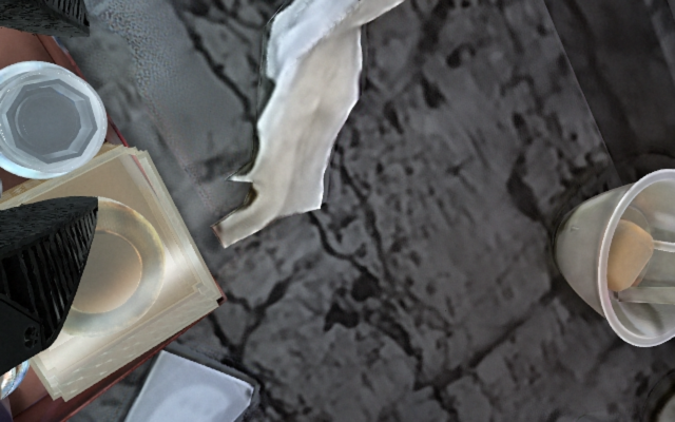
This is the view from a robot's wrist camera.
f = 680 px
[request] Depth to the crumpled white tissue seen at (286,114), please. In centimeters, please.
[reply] around 34.3 cm
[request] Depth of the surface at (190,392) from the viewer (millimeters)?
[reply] around 335 mm
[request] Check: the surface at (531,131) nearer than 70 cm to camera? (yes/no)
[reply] yes
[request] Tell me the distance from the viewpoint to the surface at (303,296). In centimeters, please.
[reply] around 37.0 cm
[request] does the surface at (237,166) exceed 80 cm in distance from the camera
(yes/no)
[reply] no
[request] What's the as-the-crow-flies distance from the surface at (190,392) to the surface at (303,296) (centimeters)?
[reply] around 7.7 cm
